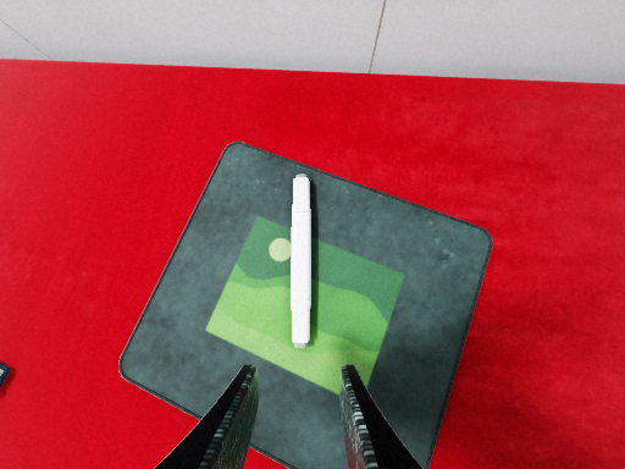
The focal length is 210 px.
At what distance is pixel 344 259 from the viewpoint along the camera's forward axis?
20.0 cm

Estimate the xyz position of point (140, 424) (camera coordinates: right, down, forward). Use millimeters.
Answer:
(-151, 168, 189)

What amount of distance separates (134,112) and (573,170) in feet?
1.50

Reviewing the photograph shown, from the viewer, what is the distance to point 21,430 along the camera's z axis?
19.5cm

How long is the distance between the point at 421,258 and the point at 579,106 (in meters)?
0.22

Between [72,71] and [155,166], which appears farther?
[72,71]

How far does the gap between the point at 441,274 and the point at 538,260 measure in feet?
0.29

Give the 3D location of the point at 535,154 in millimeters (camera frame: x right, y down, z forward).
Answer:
(216, -78, 208)

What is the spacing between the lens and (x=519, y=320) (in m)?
0.18

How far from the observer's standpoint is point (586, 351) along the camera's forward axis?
0.18 metres

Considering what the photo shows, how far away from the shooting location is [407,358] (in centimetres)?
18.3

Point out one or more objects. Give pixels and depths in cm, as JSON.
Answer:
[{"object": "white pen", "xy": [299, 237], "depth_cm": 19.0}]

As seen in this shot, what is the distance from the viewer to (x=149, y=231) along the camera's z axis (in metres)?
0.22

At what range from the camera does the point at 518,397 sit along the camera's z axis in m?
0.17

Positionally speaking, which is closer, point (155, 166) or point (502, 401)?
point (502, 401)

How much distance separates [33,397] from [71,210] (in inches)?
7.04

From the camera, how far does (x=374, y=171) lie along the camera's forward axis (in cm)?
21.5
